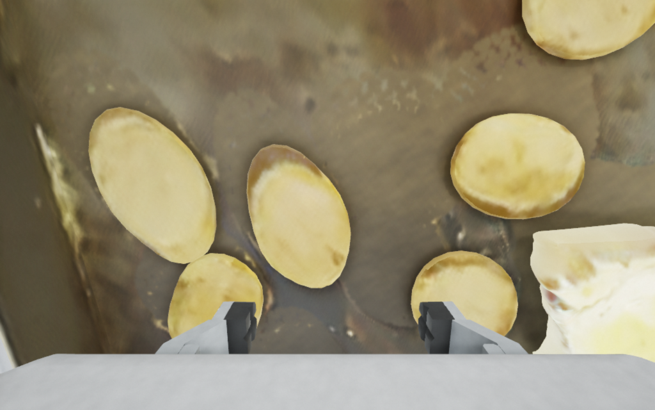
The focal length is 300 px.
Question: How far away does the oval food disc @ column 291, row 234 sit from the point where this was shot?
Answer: Its depth is about 211 millimetres.

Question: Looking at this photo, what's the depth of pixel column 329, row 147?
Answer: Depth: 208 millimetres.

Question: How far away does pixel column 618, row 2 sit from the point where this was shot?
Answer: I'd say 181 millimetres.

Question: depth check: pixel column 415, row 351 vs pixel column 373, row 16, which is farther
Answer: Pixel column 415, row 351 is the more distant one.

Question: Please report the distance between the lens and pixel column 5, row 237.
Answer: That's 181 millimetres.

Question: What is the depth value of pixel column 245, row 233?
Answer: 222 millimetres or so.

